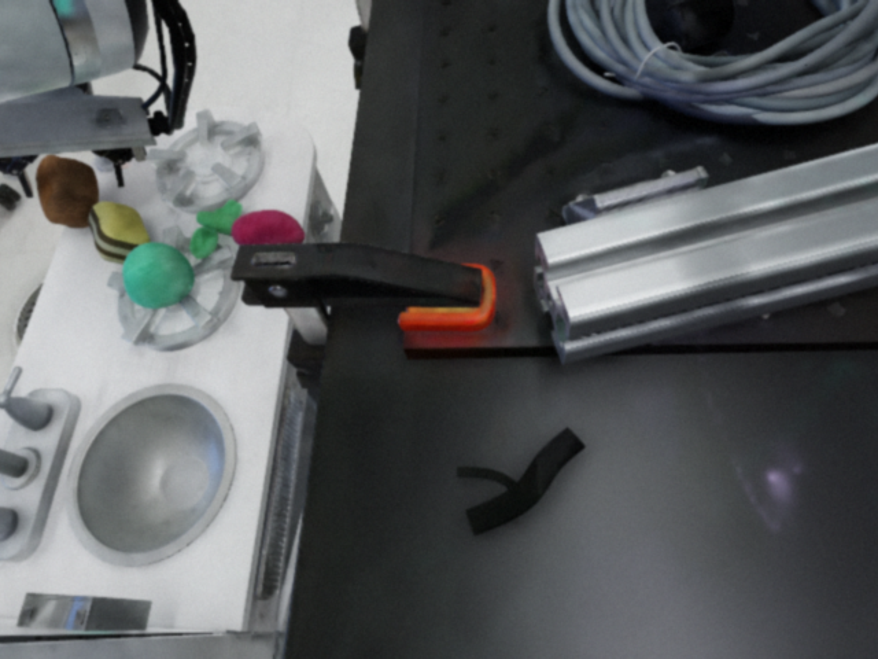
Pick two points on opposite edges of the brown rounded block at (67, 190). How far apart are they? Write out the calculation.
Real size ≈ 7.4 cm
Opposite edges: (67, 158), (67, 226)
Size in pixels = 226 - 158 = 68 px
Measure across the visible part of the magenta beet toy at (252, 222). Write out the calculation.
Real size ≈ 10.5 cm
Opposite edges: (193, 232), (292, 216)
Size in pixels = √((292 - 193)² + (232 - 216)²) = 100 px
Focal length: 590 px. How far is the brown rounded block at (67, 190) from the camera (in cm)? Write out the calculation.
Depth = focal length × real size / size in pixels = 590 × 7.4 / 68 = 64.2 cm
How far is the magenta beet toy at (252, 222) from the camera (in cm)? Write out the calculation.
Depth = focal length × real size / size in pixels = 590 × 10.5 / 100 = 62.0 cm
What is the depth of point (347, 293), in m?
0.243
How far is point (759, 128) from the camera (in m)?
0.263
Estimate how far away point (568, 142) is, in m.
0.278
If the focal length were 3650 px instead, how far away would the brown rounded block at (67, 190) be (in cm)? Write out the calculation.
Depth = focal length × real size / size in pixels = 3650 × 7.4 / 68 = 397.2 cm
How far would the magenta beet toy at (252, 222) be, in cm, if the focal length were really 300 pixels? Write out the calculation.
Depth = focal length × real size / size in pixels = 300 × 10.5 / 100 = 31.5 cm
